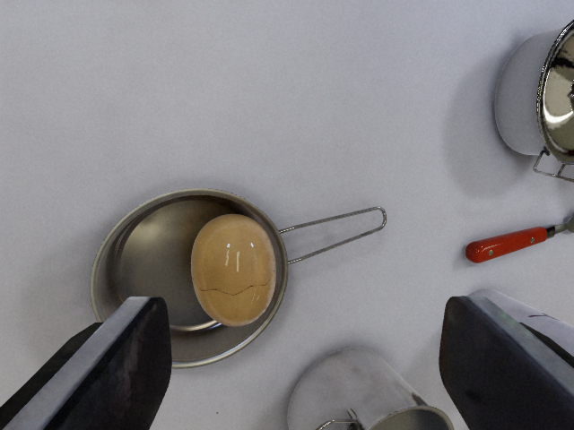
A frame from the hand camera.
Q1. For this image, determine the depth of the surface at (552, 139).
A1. Approximately 23.9 cm.

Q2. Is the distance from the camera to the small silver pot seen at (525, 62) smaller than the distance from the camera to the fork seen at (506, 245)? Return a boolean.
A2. True

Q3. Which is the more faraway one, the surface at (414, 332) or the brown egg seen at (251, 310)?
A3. The surface at (414, 332).

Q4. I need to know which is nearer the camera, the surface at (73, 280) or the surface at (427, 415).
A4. The surface at (73, 280).

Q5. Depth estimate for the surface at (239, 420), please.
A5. Approximately 23.8 cm.

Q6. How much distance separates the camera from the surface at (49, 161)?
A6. Approximately 16.4 cm.

